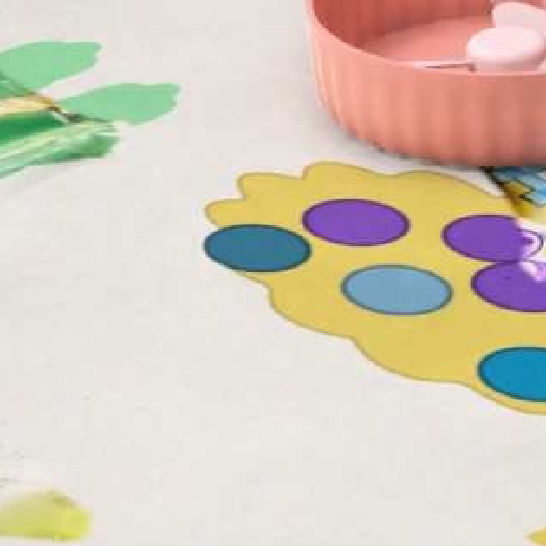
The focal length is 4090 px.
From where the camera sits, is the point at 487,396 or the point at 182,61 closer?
the point at 487,396

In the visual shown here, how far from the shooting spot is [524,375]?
0.942 meters

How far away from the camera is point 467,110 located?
1034 mm

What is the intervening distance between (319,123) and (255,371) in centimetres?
14.1

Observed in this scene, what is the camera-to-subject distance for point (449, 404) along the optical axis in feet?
3.054

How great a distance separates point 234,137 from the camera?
1.068 meters

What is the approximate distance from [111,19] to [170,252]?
0.153m

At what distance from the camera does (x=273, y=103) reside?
1.088 metres

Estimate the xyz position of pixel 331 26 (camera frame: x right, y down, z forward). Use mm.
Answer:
(16, -66, 1100)

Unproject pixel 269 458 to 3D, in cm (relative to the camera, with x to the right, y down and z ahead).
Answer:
(-0.1, 4.1, 91.1)

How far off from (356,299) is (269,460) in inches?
3.20

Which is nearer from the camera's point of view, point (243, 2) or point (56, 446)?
point (56, 446)

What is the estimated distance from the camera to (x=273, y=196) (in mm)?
1034

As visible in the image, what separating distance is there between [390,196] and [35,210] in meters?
0.090

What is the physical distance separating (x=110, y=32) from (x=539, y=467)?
10.93 inches

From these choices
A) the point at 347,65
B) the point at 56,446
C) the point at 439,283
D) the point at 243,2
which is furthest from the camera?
the point at 243,2

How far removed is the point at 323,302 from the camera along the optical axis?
3.213 ft

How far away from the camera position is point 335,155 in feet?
3.464

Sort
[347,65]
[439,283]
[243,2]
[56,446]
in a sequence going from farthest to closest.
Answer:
[243,2] → [347,65] → [439,283] → [56,446]

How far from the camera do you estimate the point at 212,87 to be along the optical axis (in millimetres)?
1098

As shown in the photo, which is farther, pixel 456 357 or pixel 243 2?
pixel 243 2

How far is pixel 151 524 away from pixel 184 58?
0.257m

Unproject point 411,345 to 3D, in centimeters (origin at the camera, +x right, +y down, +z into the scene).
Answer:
(3.3, 1.7, 95.8)
